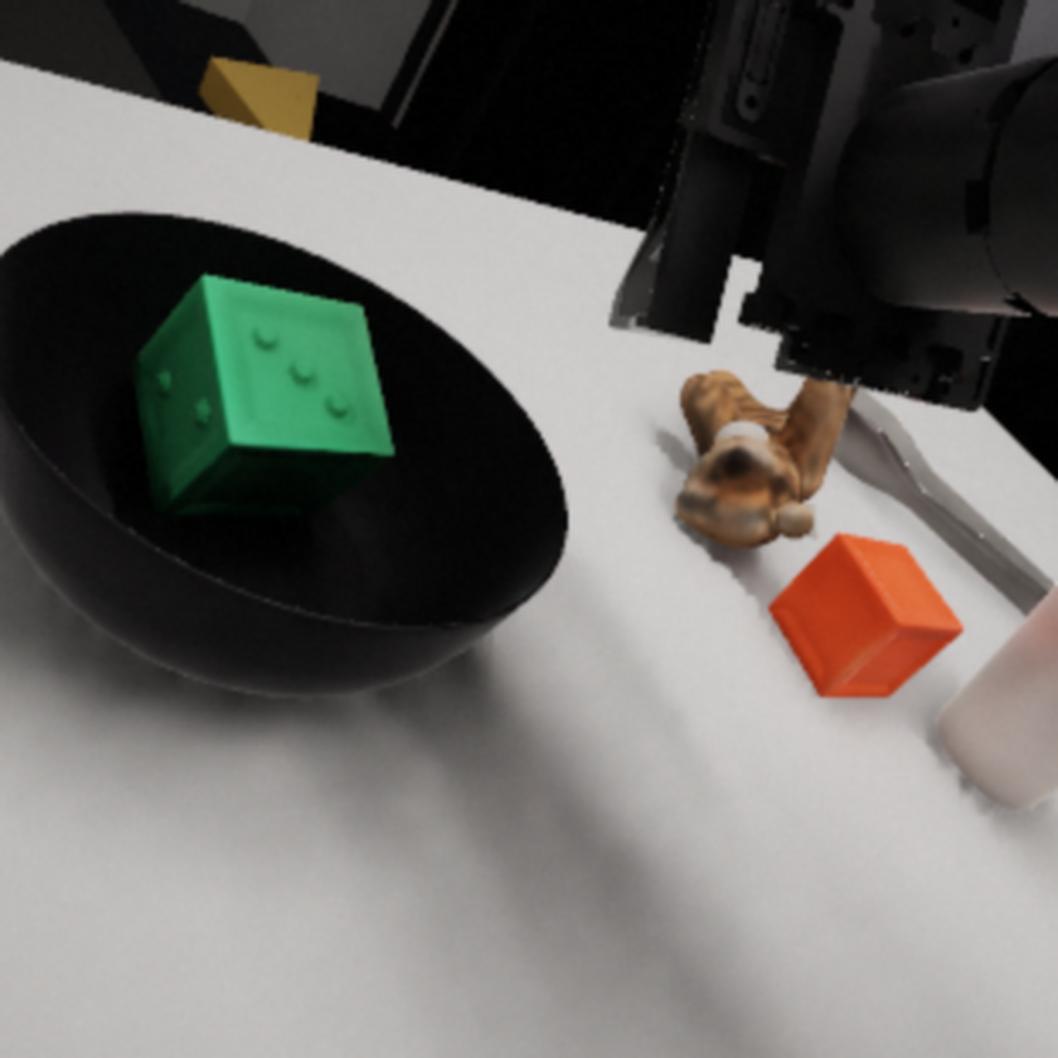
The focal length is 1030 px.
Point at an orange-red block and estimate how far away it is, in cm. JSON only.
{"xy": [865, 641], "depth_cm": 45.7}
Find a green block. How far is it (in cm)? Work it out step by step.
Location: (260, 409)
Endpoints: (136, 398), (381, 398)
Size in the image = 381 − 136 = 245 px
Real size ≈ 7.7 cm
Depth = focal length × real size / size in the image = 1030 × 7.7 / 245 = 32.4 cm
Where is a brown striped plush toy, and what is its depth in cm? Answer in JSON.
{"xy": [763, 467], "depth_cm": 49.7}
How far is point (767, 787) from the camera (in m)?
0.406
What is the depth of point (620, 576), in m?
0.453
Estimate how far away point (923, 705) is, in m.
0.525
